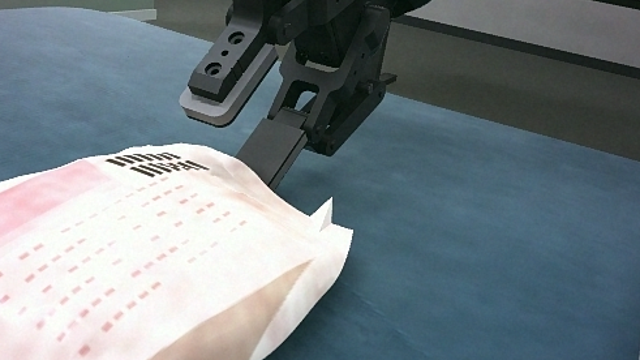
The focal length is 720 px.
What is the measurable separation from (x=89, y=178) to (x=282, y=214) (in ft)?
0.242

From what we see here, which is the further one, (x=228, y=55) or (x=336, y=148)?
(x=336, y=148)

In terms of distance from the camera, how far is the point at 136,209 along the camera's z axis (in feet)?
0.708

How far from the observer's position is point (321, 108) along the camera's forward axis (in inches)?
12.58

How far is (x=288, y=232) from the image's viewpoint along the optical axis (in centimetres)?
23.9

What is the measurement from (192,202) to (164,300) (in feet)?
0.174

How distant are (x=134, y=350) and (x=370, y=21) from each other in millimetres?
202

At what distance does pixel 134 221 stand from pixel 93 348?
50 mm

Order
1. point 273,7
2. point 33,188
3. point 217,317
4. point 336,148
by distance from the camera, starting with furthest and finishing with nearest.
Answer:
point 336,148, point 273,7, point 33,188, point 217,317

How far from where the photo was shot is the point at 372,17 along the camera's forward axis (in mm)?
325

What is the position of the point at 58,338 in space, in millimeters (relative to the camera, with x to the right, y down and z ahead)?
(-61, 37, 165)

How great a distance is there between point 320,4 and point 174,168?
0.287 ft

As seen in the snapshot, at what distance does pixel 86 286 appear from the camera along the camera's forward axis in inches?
6.92

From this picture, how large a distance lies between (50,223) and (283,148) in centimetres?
12.9

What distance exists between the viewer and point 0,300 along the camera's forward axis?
0.563 ft

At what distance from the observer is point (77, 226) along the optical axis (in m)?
0.200

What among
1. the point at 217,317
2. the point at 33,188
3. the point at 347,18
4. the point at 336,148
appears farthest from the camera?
the point at 336,148

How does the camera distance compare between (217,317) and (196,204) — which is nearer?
(217,317)

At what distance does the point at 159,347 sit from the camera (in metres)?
0.173

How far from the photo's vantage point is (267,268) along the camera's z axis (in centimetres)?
21.3

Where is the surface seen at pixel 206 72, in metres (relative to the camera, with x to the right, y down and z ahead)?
(-0.042, -0.039, 0.265)

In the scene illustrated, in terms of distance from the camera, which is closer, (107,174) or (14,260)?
(14,260)

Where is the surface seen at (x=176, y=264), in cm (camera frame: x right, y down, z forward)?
(-3.9, 2.3, 19.7)
